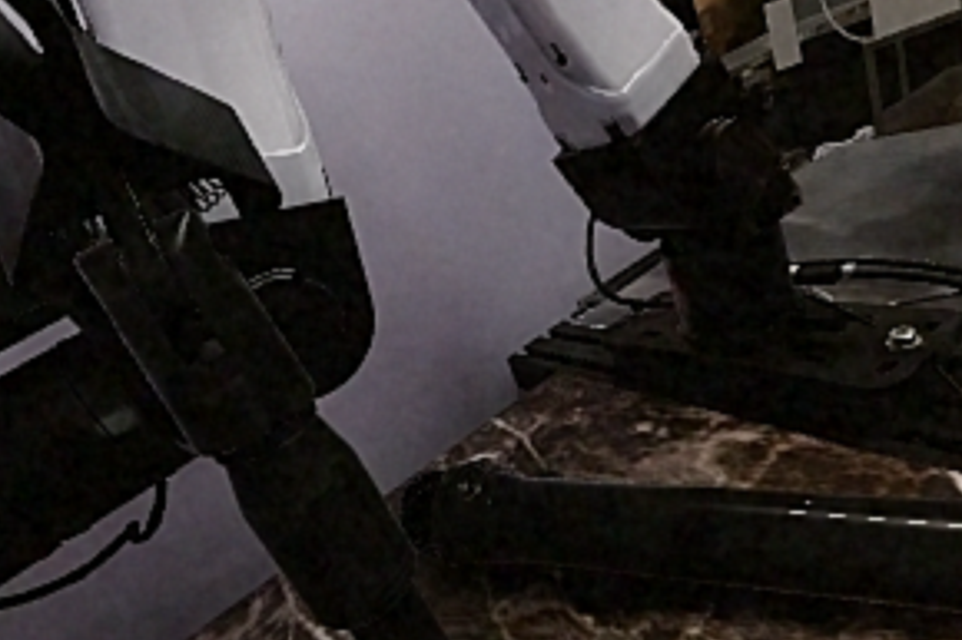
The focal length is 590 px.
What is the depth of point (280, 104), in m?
0.19
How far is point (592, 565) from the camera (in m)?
0.24
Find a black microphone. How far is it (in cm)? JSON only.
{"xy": [844, 552], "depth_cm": 18.6}
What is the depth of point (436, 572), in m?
0.30
